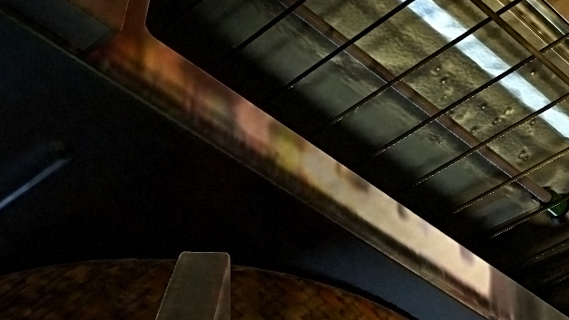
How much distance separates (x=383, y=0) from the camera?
48.7 cm

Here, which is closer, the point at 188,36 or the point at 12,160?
the point at 12,160

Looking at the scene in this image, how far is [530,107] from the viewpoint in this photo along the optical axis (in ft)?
1.761

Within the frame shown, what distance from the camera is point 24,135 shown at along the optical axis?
0.278m

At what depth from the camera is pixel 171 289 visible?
5.49 inches

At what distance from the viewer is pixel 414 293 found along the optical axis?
32.7 centimetres

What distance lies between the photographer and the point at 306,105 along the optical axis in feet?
1.797

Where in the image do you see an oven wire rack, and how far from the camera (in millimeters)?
(564, 78), 408 millimeters

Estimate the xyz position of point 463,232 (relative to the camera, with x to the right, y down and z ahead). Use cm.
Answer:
(10.5, 4.2, 61.9)

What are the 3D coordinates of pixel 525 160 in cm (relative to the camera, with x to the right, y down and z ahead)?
(13.0, 0.0, 57.1)

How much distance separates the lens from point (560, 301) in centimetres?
55.0

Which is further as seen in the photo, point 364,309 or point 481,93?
point 481,93

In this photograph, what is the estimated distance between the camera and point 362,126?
21.96 inches

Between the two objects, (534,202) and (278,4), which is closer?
(278,4)

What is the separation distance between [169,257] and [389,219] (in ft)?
0.220

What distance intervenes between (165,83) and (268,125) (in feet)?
0.117

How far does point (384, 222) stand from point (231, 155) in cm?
5.9

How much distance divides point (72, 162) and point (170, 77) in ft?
0.123
